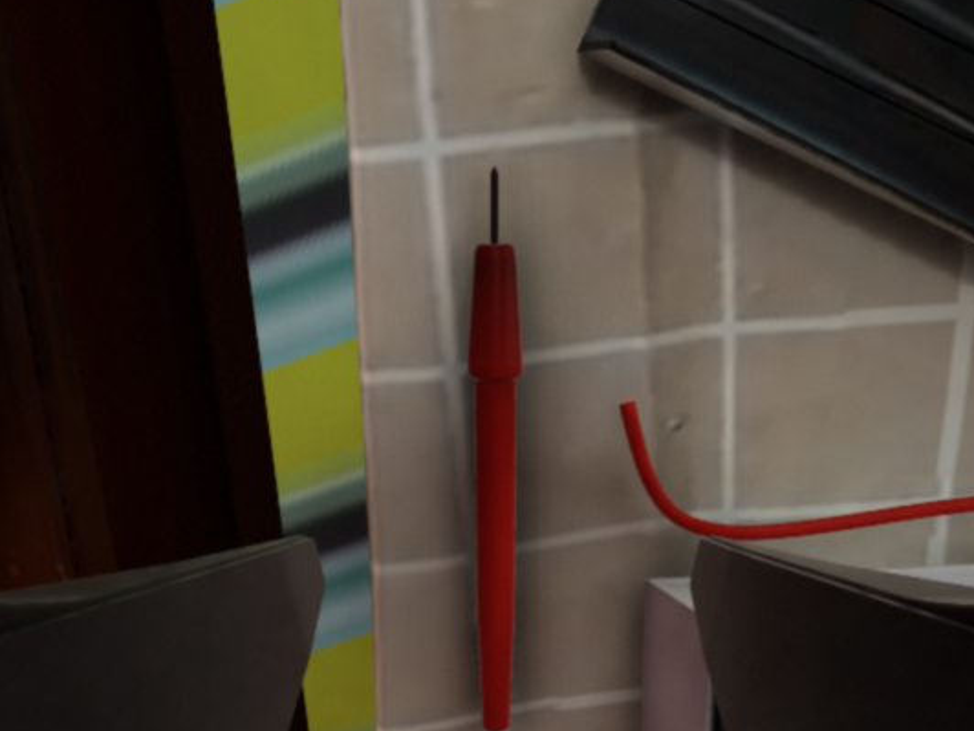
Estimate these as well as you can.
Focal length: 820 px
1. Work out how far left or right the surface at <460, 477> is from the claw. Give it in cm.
1.0 cm left
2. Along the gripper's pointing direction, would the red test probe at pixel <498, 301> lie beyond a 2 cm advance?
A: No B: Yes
B
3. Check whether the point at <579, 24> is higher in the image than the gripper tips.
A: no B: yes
B
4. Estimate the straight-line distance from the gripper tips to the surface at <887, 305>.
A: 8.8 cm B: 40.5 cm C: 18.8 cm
A
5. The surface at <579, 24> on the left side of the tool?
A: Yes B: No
B
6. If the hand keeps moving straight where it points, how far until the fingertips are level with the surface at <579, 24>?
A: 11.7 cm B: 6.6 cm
B
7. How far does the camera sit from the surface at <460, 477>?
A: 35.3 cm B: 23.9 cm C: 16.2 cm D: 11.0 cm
C
